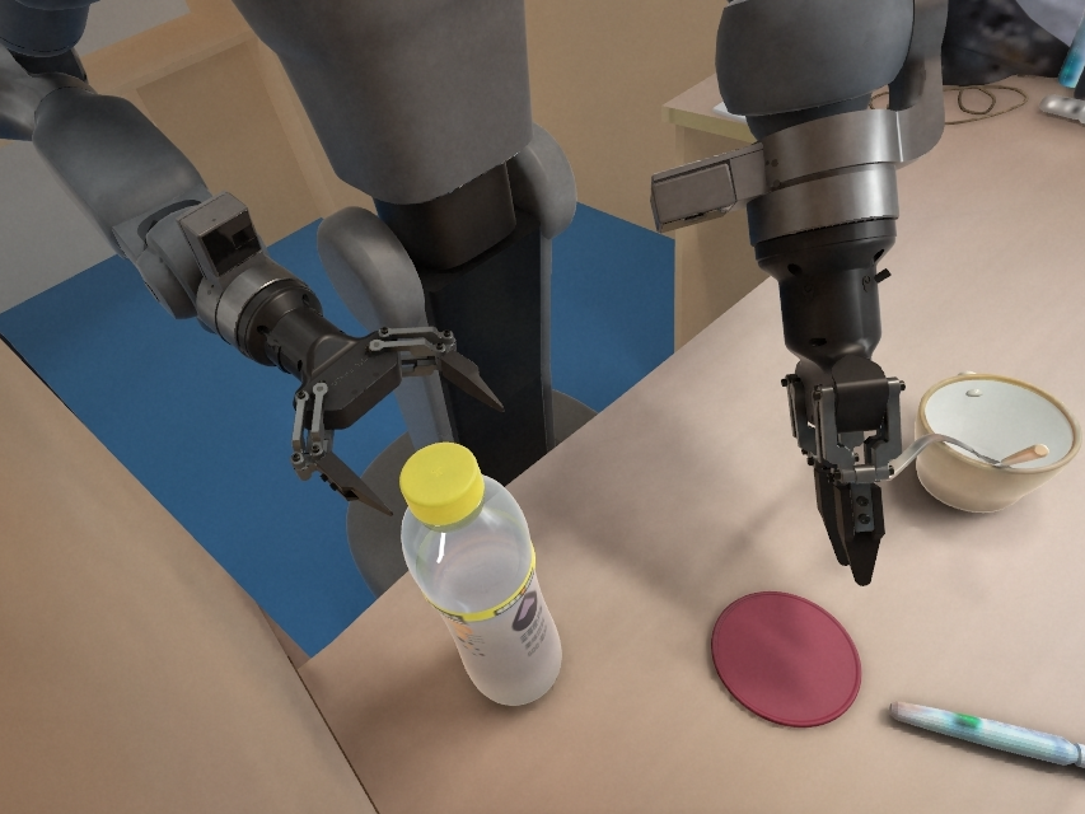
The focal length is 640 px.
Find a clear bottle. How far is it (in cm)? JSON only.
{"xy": [513, 637], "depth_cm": 38.3}
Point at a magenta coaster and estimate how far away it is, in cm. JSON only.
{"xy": [796, 637], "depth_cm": 44.3}
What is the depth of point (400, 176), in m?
0.554
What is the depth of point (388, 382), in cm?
46.3
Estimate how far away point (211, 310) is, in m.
0.488
